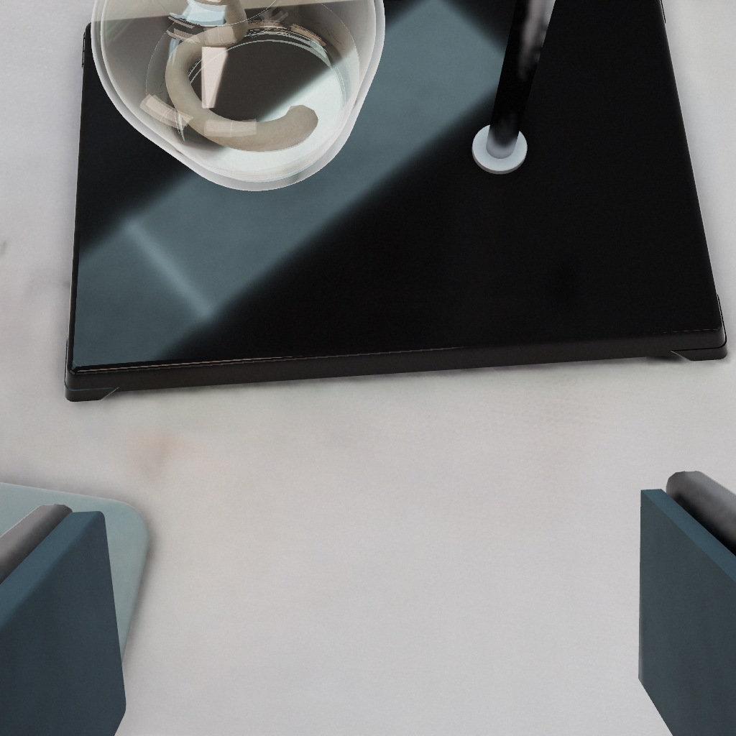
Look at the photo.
(1) How far is the surface at column 218, row 652 from where the picture was taken?
Options: 87.5cm | 34.9cm | 22.0cm | 55.2cm
Solution: 22.0cm
(2) Distance of the surface at column 111, row 707 from the lens?
Options: 7.8cm | 12.7cm
Solution: 7.8cm
(3) Measure the surface at column 509, row 453 to the surface at column 218, row 652, straight line.
Options: 9.7cm | 18.2cm
Solution: 9.7cm
